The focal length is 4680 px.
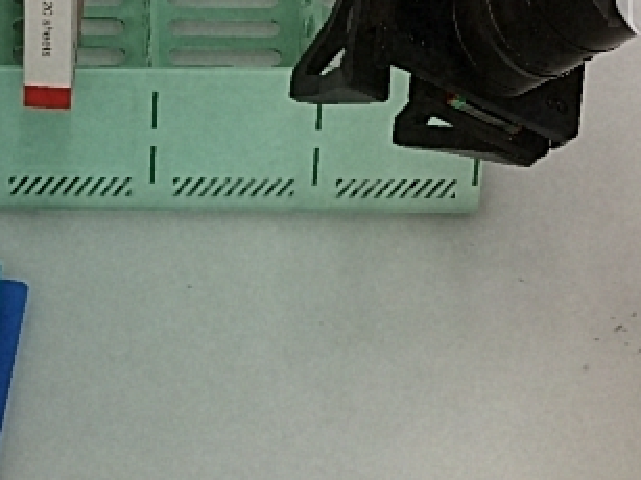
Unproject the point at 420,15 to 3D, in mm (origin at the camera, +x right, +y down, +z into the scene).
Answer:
(42, -94, 1962)

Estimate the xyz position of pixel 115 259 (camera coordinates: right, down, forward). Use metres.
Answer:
(-0.099, 0.010, 2.277)

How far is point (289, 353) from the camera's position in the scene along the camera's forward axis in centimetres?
223.2

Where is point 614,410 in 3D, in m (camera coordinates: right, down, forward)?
(0.139, 0.080, 2.215)

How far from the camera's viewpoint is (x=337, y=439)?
2.190 meters

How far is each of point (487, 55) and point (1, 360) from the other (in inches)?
14.33

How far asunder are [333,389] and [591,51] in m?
0.338

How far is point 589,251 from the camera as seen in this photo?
229.9 centimetres

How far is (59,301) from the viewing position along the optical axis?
2.252 m

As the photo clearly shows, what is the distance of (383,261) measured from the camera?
228.5 cm

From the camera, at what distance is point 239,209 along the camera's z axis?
90.77 inches

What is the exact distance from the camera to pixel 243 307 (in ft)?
7.399

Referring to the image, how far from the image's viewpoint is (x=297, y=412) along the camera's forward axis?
86.71 inches

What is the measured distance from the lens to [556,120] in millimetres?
1992
